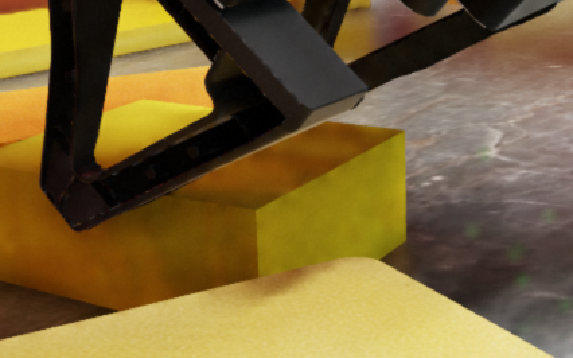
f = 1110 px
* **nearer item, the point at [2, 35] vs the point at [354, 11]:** the point at [2, 35]
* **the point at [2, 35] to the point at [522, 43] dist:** 0.25 meters
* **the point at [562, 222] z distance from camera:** 0.30 meters
